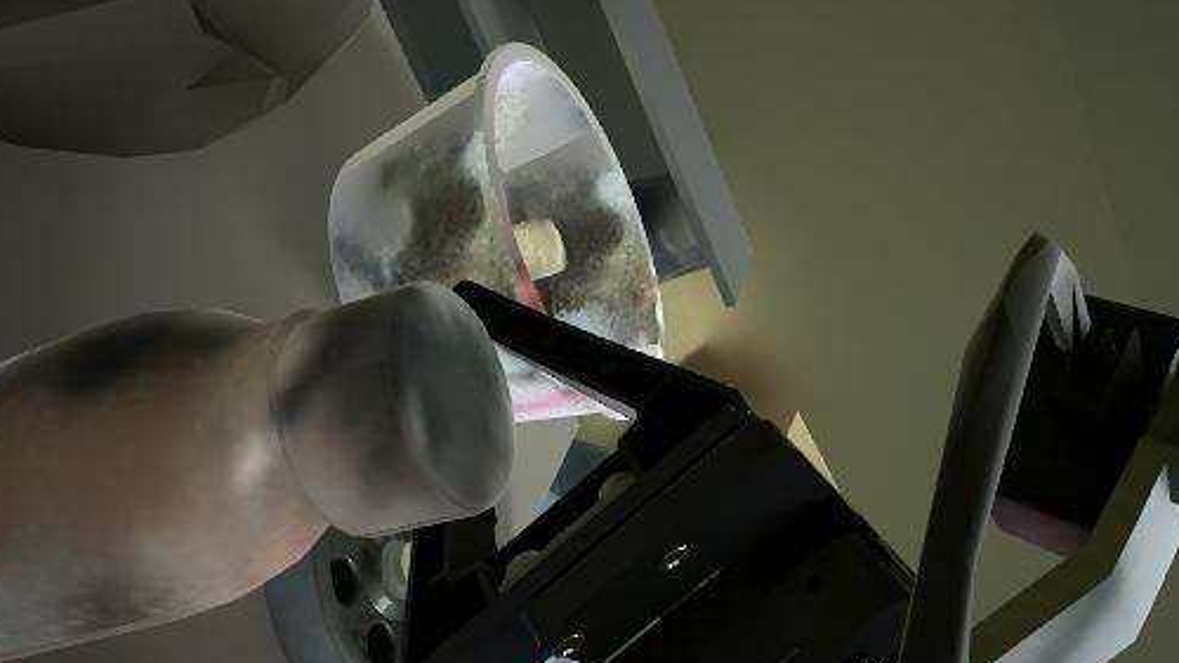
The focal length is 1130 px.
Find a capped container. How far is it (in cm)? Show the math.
Pixel: (211, 442)
Endpoints: (110, 323), (188, 615)
Size in the image = sqrt((188 - 110)**2 + (615 - 323)**2) = 302 px
Real size ~ 3.4 cm
Depth = focal length * real size / size in the image = 1130 * 3.4 / 302 = 12.7 cm
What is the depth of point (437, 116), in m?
0.255
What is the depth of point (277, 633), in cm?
20.7
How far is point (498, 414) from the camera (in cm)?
12.5
